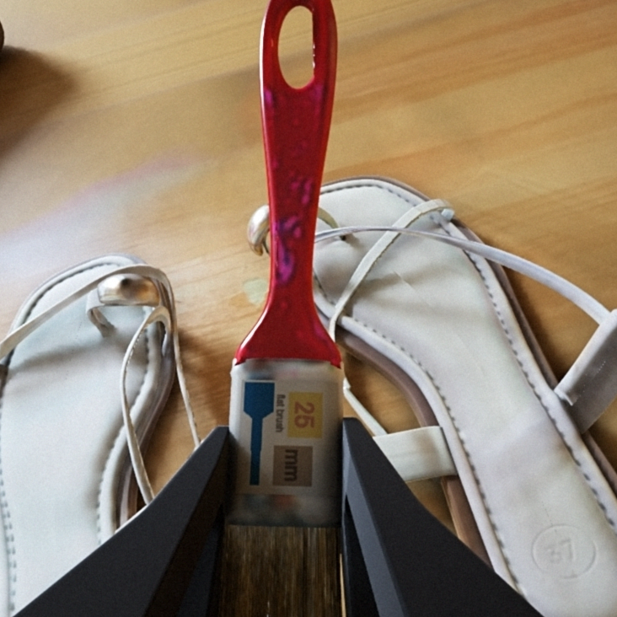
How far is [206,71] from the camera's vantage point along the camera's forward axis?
41.1cm

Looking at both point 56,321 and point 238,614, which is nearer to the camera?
point 238,614

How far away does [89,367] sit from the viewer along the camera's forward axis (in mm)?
270

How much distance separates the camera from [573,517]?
0.653ft

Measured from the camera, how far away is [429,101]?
357mm

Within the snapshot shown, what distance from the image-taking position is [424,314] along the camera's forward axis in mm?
256

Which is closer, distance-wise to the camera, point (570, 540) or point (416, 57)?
point (570, 540)

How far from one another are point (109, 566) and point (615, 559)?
0.19 metres

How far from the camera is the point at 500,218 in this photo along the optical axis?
0.30 m

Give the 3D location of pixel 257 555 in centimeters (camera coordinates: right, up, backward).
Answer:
(-0.9, -4.6, -10.2)

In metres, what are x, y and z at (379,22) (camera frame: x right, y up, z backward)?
(0.053, 0.215, -0.413)

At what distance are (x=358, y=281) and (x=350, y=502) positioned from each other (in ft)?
0.60

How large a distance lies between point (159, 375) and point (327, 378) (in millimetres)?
179

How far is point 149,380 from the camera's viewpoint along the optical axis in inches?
10.36

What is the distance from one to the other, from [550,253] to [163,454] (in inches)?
8.46

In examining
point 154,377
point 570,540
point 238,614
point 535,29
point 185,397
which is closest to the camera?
point 238,614

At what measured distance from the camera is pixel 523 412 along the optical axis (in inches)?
8.78
